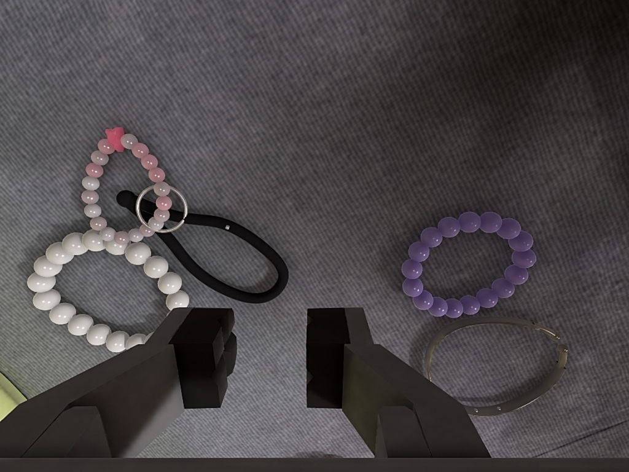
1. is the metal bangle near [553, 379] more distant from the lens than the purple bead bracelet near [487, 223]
Yep
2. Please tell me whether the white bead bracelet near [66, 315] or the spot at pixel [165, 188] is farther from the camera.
The white bead bracelet near [66, 315]
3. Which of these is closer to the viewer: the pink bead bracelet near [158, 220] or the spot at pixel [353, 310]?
The spot at pixel [353, 310]
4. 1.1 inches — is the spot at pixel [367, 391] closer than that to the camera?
Nope
